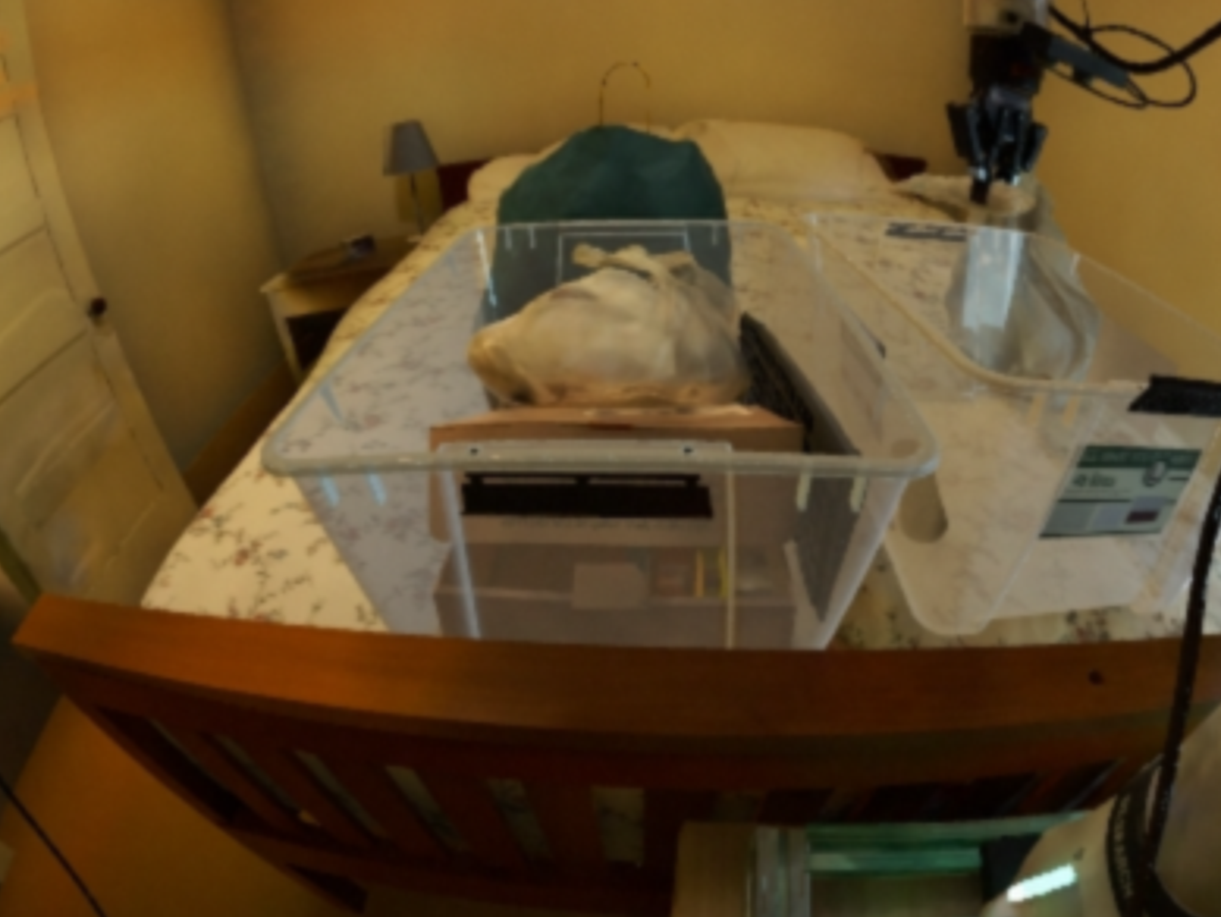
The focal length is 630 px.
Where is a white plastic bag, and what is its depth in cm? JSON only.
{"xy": [682, 337], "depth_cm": 60.9}
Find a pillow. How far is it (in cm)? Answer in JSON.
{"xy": [764, 161], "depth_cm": 159.7}
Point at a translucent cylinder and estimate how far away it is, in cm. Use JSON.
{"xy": [999, 199], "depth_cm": 47.3}
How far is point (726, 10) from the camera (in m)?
1.64
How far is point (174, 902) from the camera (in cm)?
99.6
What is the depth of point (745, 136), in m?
1.60
